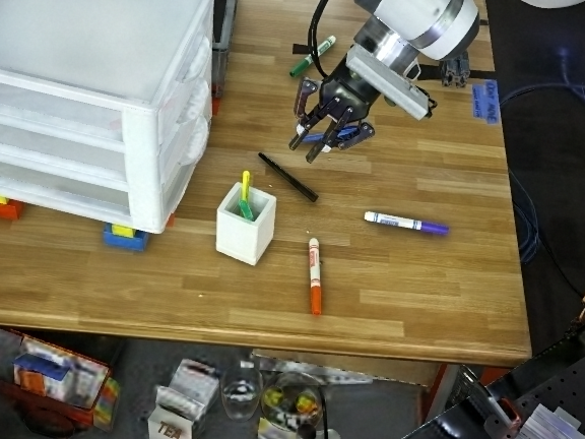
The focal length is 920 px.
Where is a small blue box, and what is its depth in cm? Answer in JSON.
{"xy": [127, 240], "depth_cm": 139.5}
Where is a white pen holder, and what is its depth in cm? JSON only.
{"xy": [250, 235], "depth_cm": 136.3}
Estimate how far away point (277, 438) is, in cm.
181.2
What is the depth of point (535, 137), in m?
2.779
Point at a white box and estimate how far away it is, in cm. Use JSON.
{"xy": [168, 420], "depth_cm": 176.7}
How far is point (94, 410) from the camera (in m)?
1.814
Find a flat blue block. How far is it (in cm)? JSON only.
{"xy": [23, 361], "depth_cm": 186.3}
